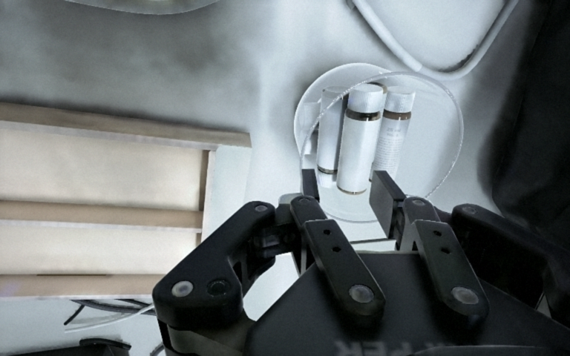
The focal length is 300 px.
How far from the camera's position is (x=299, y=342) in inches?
2.71

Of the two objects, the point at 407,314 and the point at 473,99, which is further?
the point at 473,99

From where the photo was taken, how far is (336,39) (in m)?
0.228

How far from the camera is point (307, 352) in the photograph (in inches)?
2.62

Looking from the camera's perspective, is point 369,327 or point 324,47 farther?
point 324,47

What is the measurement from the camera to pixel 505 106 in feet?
0.926

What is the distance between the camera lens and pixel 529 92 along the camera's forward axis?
252 millimetres

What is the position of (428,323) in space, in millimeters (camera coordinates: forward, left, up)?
(73, -35, -36)

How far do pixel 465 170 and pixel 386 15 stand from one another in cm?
18.7

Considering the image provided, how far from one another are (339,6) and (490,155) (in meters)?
0.224

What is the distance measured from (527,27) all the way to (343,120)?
18.2cm

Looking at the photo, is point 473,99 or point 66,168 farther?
point 473,99

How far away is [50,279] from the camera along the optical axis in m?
0.293

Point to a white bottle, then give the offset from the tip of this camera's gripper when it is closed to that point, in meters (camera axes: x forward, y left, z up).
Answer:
[357, 184], offset (0.045, -0.020, -0.001)

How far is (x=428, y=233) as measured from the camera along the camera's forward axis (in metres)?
0.098

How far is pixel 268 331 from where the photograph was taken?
71 millimetres

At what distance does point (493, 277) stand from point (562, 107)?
201 mm

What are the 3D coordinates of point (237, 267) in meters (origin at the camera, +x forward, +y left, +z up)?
(0.106, 0.017, -0.032)
